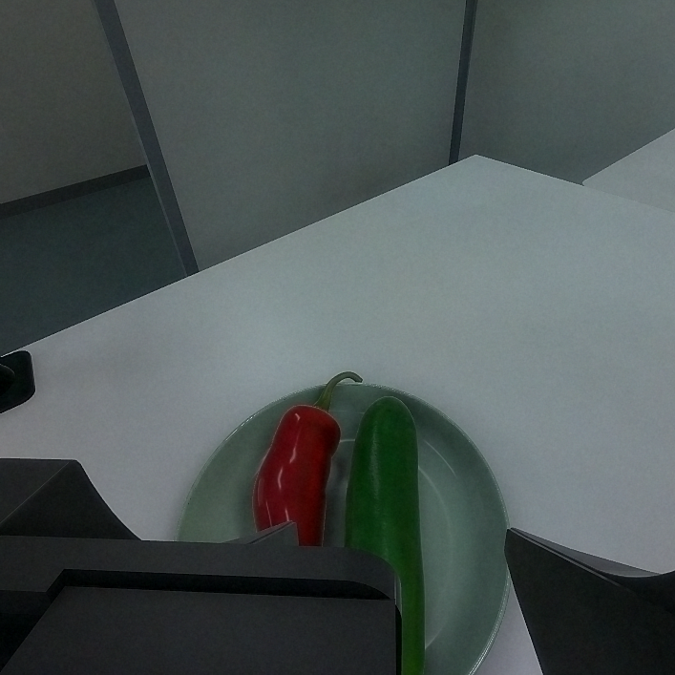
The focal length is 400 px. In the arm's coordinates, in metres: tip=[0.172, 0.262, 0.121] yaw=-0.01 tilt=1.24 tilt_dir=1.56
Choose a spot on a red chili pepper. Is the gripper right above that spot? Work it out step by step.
Red chili pepper: at (296, 500)
Where the gripper would land: (397, 599)
Error right in the picture ≈ -0.057 m
Error up in the picture ≈ 0.045 m
Picture right, in the arm's axes = (cos(yaw), sin(yaw)) = (cos(-0.01), sin(-0.01)) = (1.000, -0.010)
Picture up, in the arm's axes = (-sin(yaw), cos(yaw)) = (0.010, 1.000)
Move = error right * picture right + error up * picture up = -0.057 * (1.000, -0.010) + 0.045 * (0.010, 1.000) = (-0.057, 0.046) m
New position = tip + move = (0.172, 0.262) + (-0.057, 0.046) = (0.115, 0.308) m
Length of the move = sqrt((-0.057)^2 + 0.046^2) = 0.073 m
Lined up (within 0.02 m)? 0.073 >= 0.02, so no
